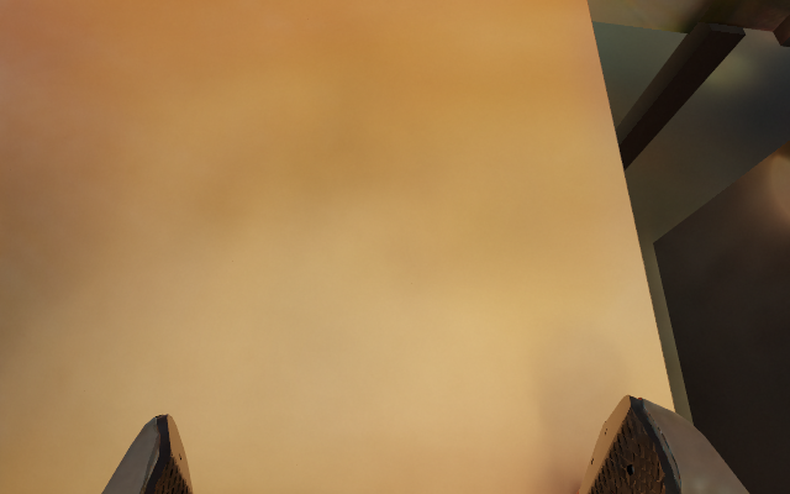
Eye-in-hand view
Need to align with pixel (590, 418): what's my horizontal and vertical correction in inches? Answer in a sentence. Shift it 5.7 in right and 6.3 in down.
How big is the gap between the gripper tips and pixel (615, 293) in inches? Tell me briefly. My estimate: 11.4 in.
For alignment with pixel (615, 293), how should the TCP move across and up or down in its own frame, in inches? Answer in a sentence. The gripper should go 7.5 in right and 4.5 in down.
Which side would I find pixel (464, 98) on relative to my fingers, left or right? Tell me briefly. Right, that's it.
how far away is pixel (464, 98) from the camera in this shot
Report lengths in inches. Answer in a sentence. The depth is 17.3 in.
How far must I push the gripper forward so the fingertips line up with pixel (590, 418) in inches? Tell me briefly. Close to 4.0 in.
